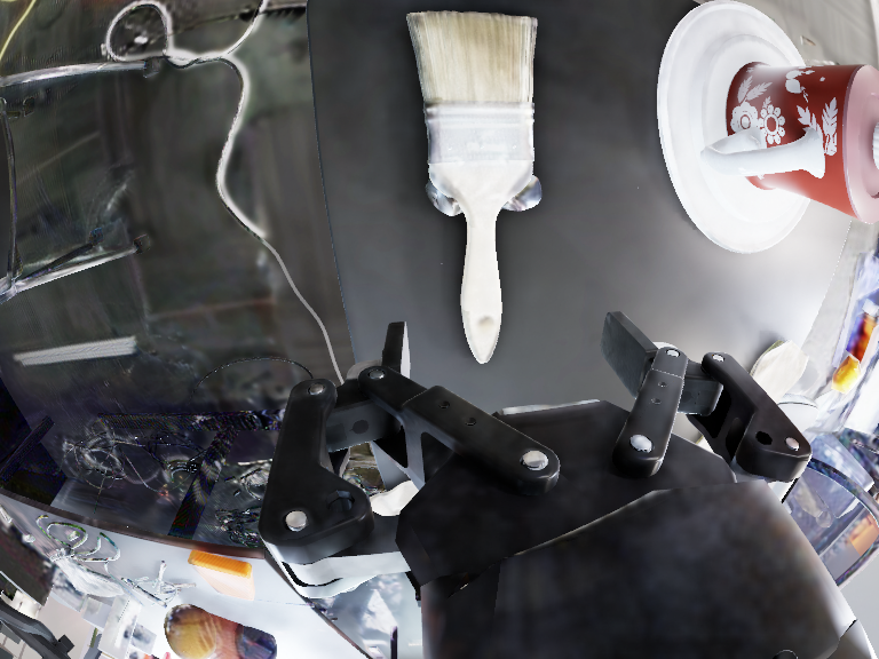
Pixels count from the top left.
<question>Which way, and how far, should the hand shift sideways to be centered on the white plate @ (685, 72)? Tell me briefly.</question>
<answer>5.0 in to the right.</answer>
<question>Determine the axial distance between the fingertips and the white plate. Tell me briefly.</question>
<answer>Around 2.2 in to go.</answer>
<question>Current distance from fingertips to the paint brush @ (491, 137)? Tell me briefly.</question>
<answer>3.8 in away.</answer>
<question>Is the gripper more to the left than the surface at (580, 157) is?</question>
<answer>Yes</answer>
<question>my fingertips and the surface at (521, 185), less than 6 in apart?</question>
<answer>Yes</answer>
